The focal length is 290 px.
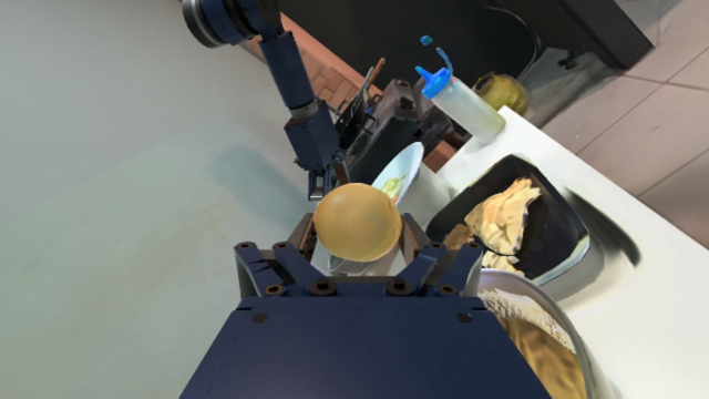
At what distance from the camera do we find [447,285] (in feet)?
0.36

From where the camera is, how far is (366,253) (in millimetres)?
178

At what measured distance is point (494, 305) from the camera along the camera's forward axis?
0.30m

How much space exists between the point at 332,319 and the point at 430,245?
7.3 centimetres

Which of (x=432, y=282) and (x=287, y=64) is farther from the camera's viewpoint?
(x=287, y=64)

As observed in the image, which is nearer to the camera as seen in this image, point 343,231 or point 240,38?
point 343,231

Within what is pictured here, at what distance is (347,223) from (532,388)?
120 millimetres

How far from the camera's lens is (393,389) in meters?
0.06

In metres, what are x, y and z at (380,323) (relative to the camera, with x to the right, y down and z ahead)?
(0.008, 0.036, 0.084)

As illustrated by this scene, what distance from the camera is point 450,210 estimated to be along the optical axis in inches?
20.17

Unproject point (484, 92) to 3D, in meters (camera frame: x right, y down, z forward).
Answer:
(0.754, -0.619, 1.659)

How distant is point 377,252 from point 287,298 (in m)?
0.09

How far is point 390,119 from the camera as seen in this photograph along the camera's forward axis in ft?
2.87

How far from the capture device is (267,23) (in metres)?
0.35

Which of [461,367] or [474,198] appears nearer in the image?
[461,367]

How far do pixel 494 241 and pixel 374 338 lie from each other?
0.37 metres

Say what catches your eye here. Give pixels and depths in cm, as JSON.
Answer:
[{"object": "potato", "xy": [369, 236], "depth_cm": 17.4}, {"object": "blue capped bottle", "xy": [468, 108], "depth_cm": 55.4}]

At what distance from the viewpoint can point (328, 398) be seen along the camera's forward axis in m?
0.06
